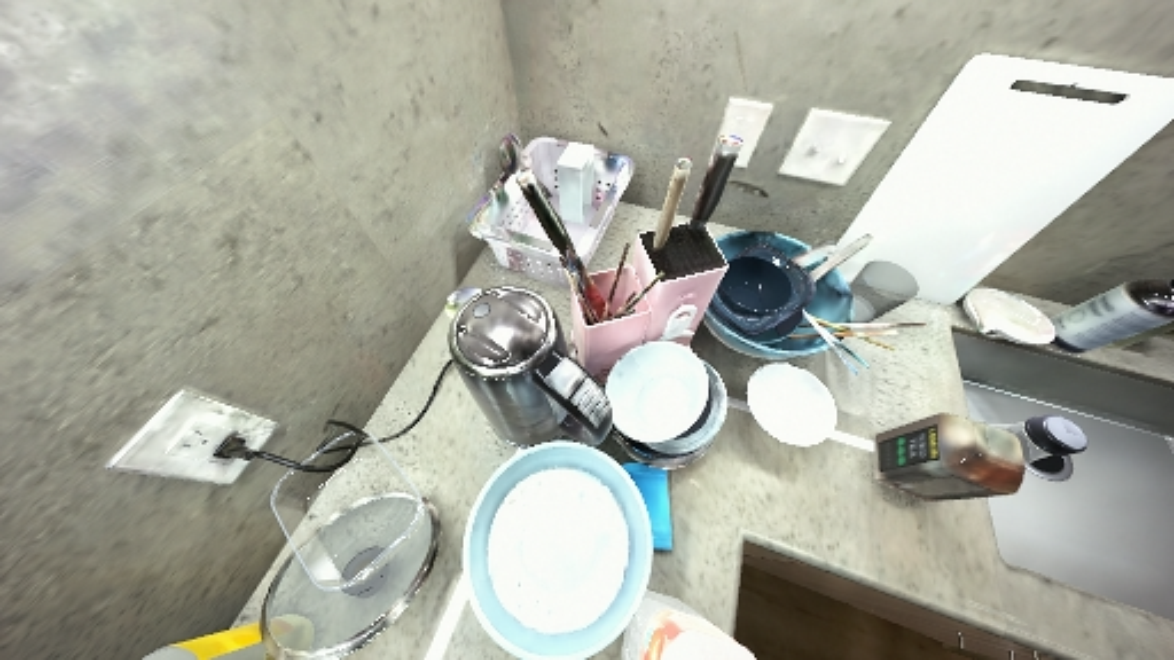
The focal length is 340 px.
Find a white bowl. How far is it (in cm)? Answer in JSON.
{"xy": [663, 386], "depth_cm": 52.8}
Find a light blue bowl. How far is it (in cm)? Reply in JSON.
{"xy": [484, 509], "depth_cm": 43.1}
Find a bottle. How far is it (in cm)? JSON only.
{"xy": [1149, 303], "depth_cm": 53.2}
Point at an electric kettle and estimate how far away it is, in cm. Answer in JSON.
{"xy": [505, 370], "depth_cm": 35.0}
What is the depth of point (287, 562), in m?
0.424
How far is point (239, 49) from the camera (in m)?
0.288
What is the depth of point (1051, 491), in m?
0.654
